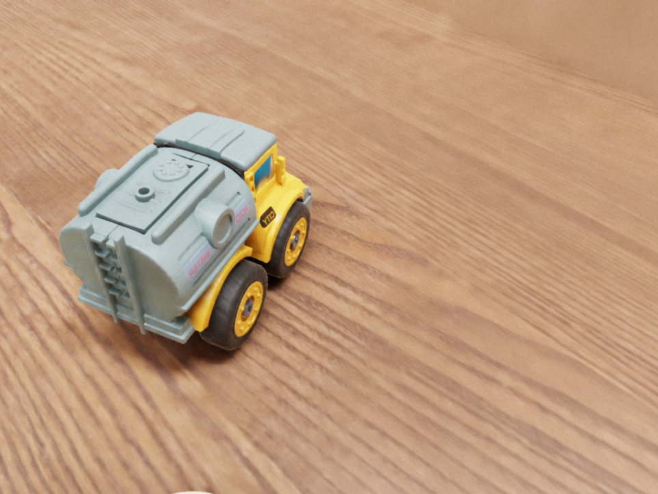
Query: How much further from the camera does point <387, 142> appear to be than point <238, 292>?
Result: ~13.4 centimetres
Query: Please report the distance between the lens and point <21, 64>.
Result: ~37.6 centimetres
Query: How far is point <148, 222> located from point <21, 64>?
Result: ~27.8 centimetres
